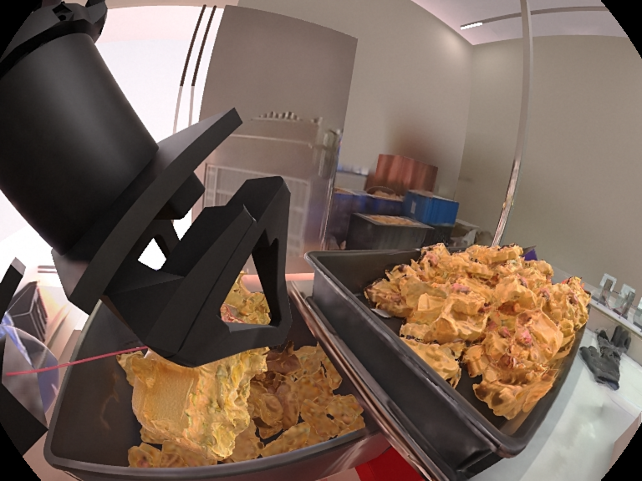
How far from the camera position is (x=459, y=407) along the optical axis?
15.5cm

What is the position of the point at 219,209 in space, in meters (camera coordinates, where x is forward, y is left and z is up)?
(0.072, 0.031, 0.009)

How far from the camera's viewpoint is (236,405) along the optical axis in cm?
9.5

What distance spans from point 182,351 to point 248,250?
3.3cm

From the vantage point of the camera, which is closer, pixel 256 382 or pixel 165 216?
pixel 165 216

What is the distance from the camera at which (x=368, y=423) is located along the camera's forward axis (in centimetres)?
46.9

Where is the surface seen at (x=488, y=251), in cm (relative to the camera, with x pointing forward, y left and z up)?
(45.1, -35.0, -2.4)

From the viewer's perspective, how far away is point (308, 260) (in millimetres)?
421

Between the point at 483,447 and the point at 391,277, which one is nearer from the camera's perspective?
the point at 483,447

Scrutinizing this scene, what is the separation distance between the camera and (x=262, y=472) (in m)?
0.217

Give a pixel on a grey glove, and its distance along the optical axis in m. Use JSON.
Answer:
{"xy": [583, 354], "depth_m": 0.309}

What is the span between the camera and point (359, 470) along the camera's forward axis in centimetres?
42.3

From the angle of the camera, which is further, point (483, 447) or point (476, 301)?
point (476, 301)

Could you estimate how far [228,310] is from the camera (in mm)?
105

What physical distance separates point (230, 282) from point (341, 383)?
2.079ft

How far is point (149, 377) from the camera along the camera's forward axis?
97mm

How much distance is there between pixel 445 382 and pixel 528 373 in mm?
142

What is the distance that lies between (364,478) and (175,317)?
65.1 centimetres
